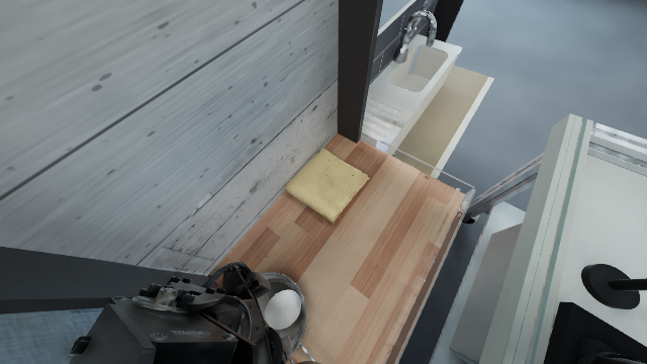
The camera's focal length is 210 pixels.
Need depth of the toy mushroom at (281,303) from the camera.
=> 24.1 cm
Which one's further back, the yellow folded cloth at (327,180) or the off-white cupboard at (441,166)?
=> the off-white cupboard
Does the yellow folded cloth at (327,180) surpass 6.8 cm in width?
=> yes
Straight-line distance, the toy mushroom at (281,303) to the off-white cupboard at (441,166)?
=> 41.1 cm
